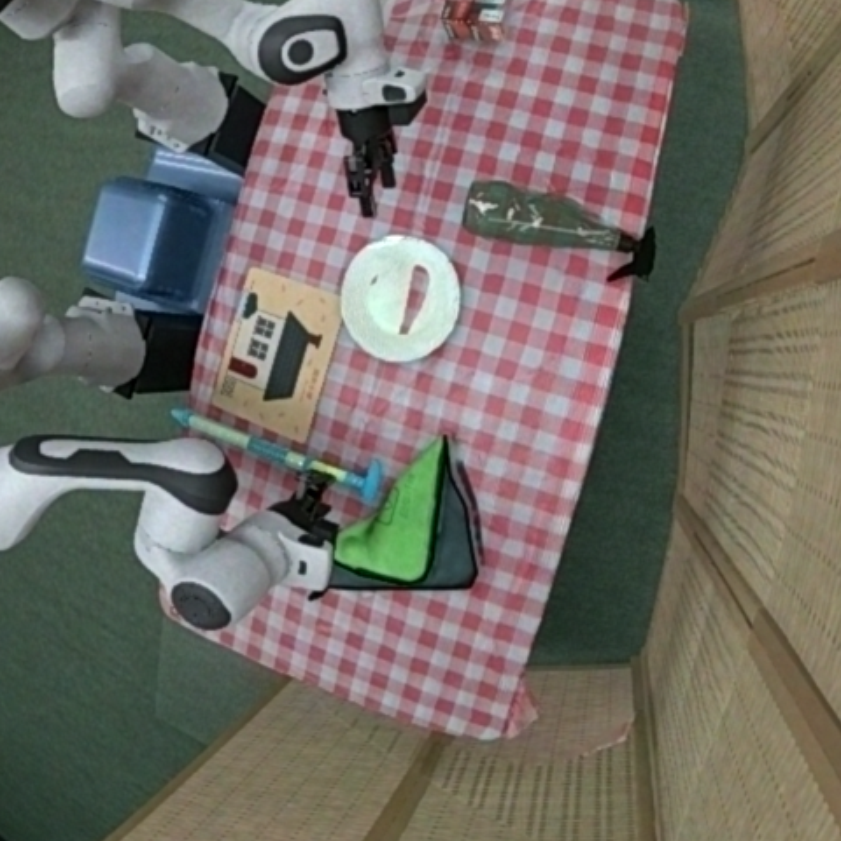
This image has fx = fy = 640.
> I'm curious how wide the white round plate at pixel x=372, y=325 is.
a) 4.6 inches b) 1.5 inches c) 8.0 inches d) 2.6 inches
c) 8.0 inches
